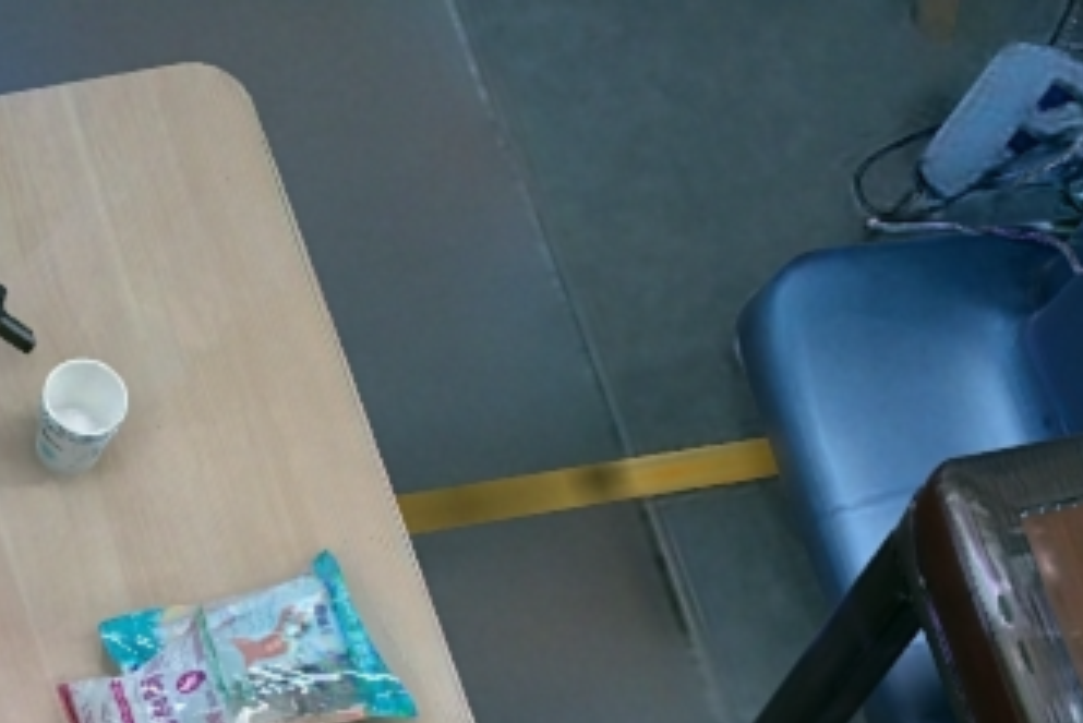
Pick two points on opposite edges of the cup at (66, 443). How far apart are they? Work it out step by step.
Real size ≈ 5.7 cm
Endpoints: (38, 435), (101, 453)
Size in pixels = sqrt((101 - 38)^2 + (453 - 435)^2) = 66 px
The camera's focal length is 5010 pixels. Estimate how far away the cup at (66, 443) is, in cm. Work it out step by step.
Depth = focal length * real size / size in pixels = 5010 * 5.7 / 66 = 432.7 cm
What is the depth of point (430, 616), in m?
4.415
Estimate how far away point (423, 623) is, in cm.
441.1
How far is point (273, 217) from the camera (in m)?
4.553
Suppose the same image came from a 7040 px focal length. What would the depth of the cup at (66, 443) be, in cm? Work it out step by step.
Depth = focal length * real size / size in pixels = 7040 * 5.7 / 66 = 608.0 cm
